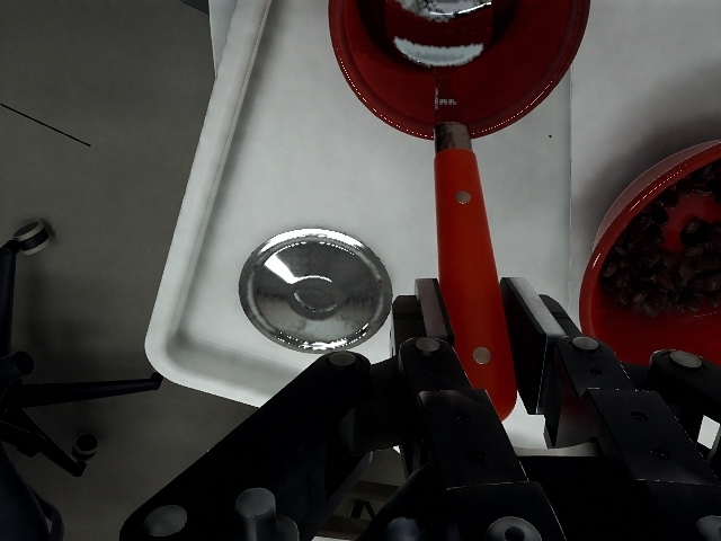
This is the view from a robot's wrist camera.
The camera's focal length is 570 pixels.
- est. distance the spot at (346, 348) to the spot at (277, 499) (mm): 297
- estimated 3D distance, the spot at (615, 434) to the spot at (628, 60) (mm): 249
- the spot at (126, 170) distance from the spot at (710, 251) (mm): 1040
- estimated depth of the spot at (346, 348) (mm): 391
- nearest to cam (the spot at (615, 434)|the spot at (126, 170)): spot at (615, 434)
- distance from camera to the spot at (710, 251) (mm): 331
